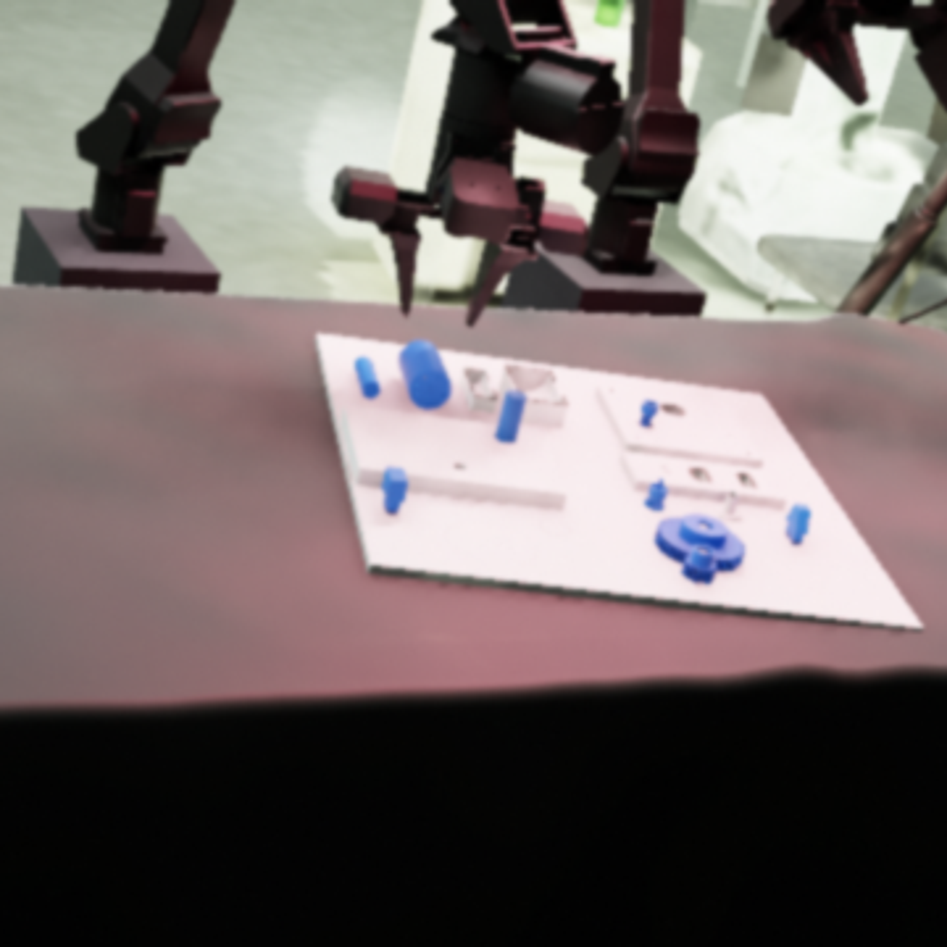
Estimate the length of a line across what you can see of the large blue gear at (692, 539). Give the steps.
Physical size: about 6.3 cm
Edges: (655, 531), (743, 550)
Apparent size = sqrt((743 - 655)^2 + (550 - 531)^2) = 90 px
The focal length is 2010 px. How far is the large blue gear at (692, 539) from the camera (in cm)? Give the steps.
Distance = focal length * physical size / apparent size = 2010 * 6.3 / 90 = 140.7 cm
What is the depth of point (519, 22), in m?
1.432
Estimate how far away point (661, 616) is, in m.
1.310
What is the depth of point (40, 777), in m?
1.086
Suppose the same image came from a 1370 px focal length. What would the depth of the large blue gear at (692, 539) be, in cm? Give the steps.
Distance = focal length * physical size / apparent size = 1370 * 6.3 / 90 = 95.9 cm
